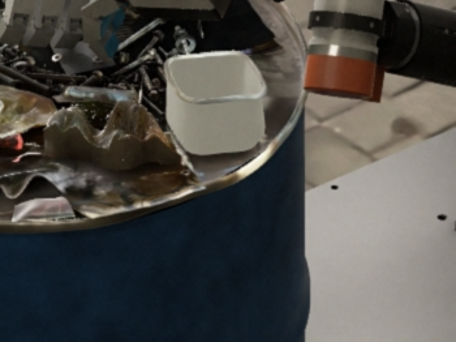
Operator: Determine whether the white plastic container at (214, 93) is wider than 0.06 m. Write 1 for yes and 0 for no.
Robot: 1
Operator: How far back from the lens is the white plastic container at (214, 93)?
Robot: Around 3.9 m
